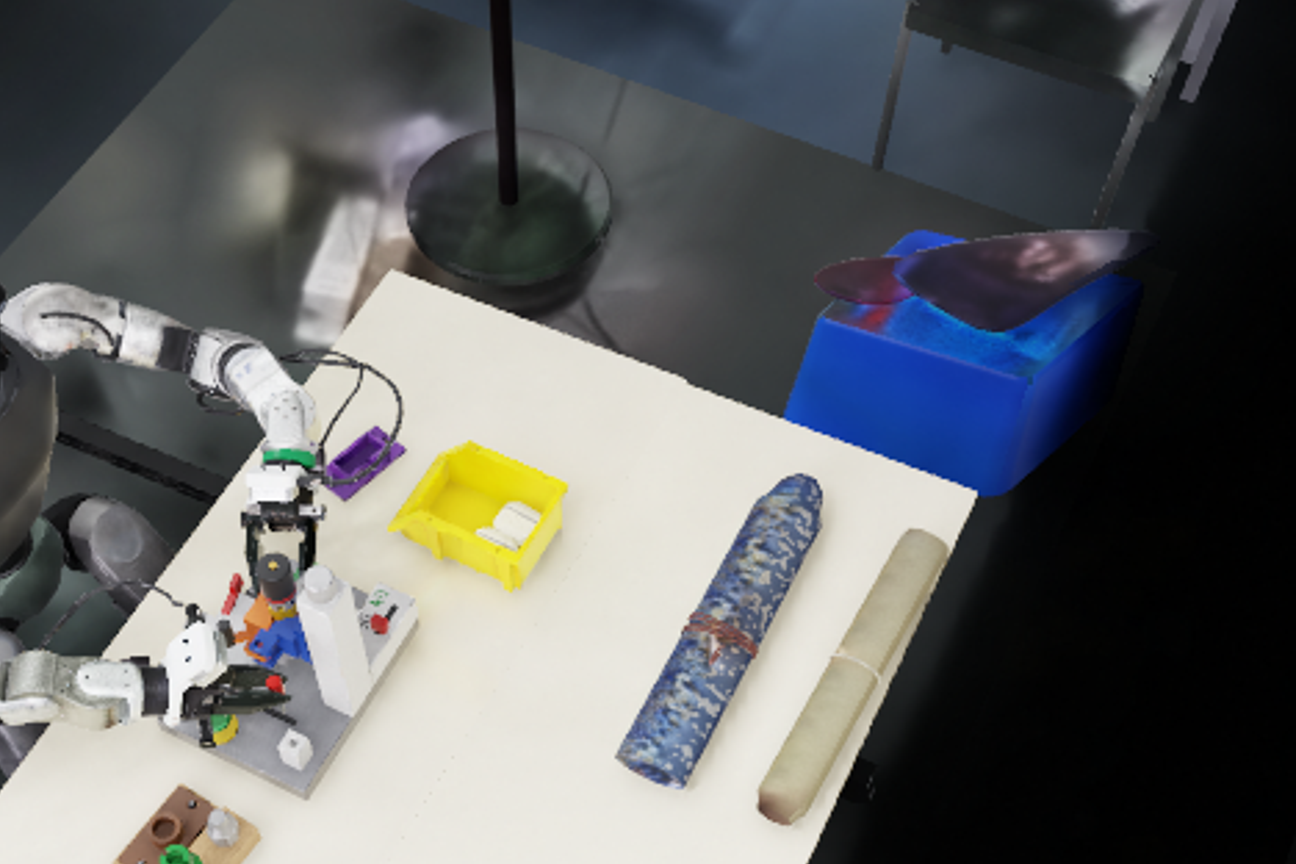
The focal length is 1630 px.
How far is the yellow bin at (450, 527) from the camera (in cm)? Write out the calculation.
True size ≈ 17.2 cm
Edge pixels: (418, 482), (549, 542)
Size in pixels = √((549 − 418)² + (542 − 482)²) = 144 px
Depth = focal length × true size / size in pixels = 1630 × 17.2 / 144 = 194.7 cm
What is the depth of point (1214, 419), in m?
2.883
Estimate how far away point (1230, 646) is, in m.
2.659
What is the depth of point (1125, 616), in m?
2.691
